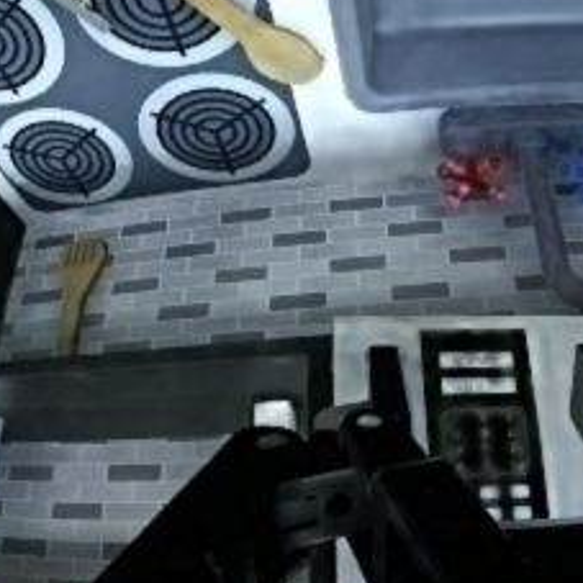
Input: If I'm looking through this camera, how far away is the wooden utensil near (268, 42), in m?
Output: The camera is 0.398 m from the wooden utensil near (268, 42).
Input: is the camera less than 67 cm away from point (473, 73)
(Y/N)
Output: Y.
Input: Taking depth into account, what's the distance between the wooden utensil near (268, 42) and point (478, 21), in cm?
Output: Just about 17.2 cm.
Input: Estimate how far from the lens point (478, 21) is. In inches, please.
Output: 18.0 in or so.
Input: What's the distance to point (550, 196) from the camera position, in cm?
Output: Somewhere near 41.0 cm.
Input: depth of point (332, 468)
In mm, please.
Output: Roughly 115 mm.
